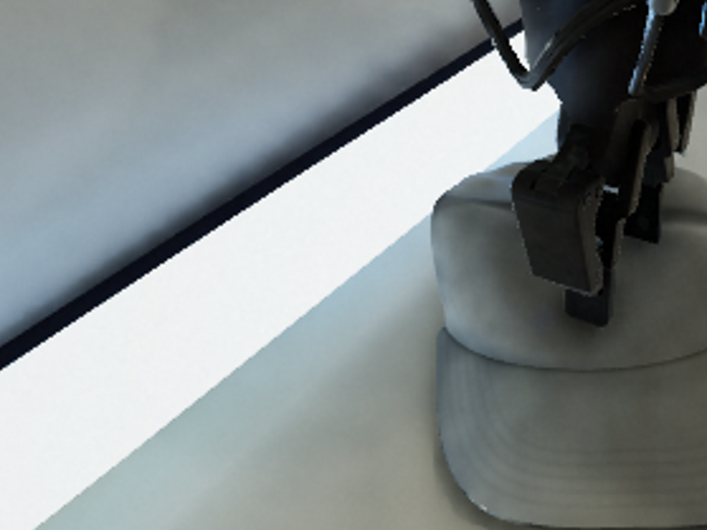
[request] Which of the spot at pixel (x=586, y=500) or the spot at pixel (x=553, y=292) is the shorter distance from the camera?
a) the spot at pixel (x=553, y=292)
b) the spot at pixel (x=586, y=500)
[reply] b
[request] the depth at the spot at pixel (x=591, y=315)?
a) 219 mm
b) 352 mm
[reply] b
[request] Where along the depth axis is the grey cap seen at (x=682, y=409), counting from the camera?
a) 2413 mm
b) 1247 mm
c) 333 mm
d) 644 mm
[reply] c
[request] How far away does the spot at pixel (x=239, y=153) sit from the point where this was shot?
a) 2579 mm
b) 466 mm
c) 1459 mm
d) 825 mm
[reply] b
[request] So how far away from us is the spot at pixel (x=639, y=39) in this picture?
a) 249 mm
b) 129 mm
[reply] a
